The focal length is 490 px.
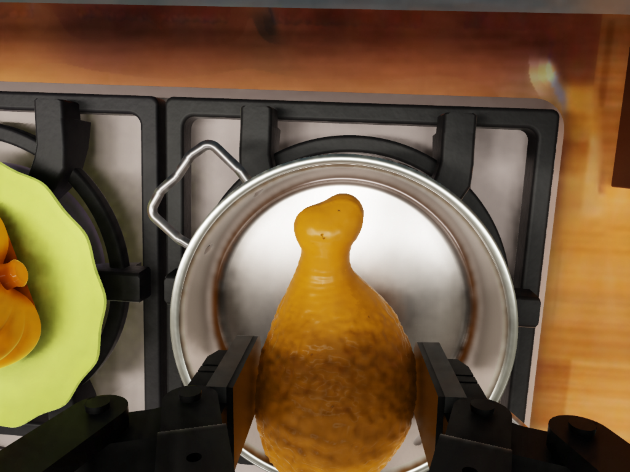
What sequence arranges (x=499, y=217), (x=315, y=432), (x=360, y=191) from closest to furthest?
(x=315, y=432) → (x=360, y=191) → (x=499, y=217)

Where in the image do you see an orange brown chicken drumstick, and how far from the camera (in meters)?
(361, 381), 0.127 meters

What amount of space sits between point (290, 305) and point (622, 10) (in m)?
0.12

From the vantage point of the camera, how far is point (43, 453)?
8.9 cm

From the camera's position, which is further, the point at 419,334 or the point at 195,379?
the point at 419,334

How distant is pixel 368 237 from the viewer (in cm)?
17.7

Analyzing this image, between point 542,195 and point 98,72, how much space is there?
18.9 cm

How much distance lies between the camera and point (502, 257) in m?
0.15

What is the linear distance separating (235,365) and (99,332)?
76mm

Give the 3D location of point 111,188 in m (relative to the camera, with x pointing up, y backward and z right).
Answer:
(0.020, -0.207, -0.085)

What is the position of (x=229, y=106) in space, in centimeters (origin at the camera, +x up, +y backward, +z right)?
(4.9, -18.7, -3.2)

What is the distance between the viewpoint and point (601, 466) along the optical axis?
0.09m

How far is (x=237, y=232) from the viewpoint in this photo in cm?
17.9

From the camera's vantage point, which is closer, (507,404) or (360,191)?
(360,191)

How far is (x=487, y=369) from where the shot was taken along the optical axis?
0.16 metres

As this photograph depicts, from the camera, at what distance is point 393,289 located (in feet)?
0.59

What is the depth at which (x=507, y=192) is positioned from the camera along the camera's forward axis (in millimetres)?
195
